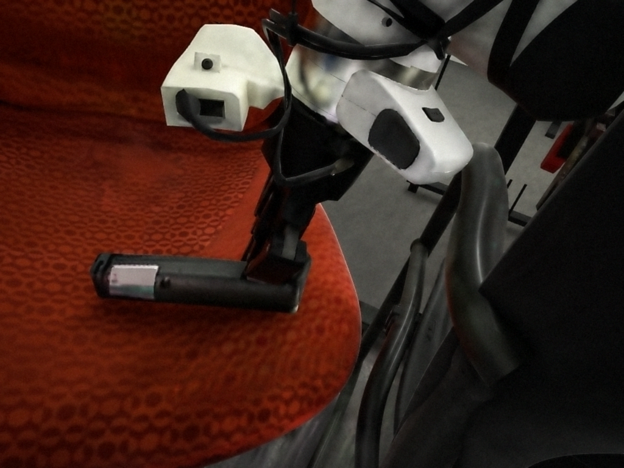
How far does the camera sit from the dark grey bar @ (133, 272), in centimetres? Tell me briefly.

Somewhere near 34.9 cm.

I'd like the distance from the camera to the surface at (226, 153). (in centimetres) Tell me briefly.

65.7 cm, roughly.

please estimate depth for the surface at (12, 81)
(in centimetres) Tell me briefly.

Close to 52.9 cm.

Tell me the distance from the viewpoint to the surface at (374, 45). (in centimetres) Tell me briefly.

Roughly 20.8 cm.

What distance is the surface at (121, 199) from the camera at, in centimetres? Tell me briefly.

Approximately 54.1 cm.

What is the depth value of the surface at (322, 457), in centimetres? Tell me briefly.

Depth: 78.4 cm.

Quick one: depth of the surface at (460, 178), in centimetres? Tell me briefly.

I'd estimate 49.5 cm.

What's the distance from my viewpoint to the surface at (315, 306), in centimetres? Tell me briefly.

Its depth is about 41.8 cm.

